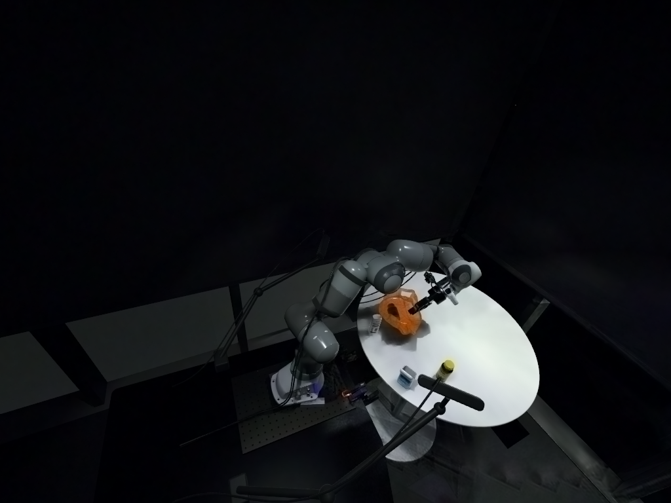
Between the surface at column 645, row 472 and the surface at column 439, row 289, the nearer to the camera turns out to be the surface at column 439, row 289.
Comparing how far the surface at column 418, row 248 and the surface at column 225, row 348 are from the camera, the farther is the surface at column 225, row 348.
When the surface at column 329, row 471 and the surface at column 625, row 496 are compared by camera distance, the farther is the surface at column 625, row 496.
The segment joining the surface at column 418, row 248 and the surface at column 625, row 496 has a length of 226 cm.
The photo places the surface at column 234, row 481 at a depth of 94 cm.
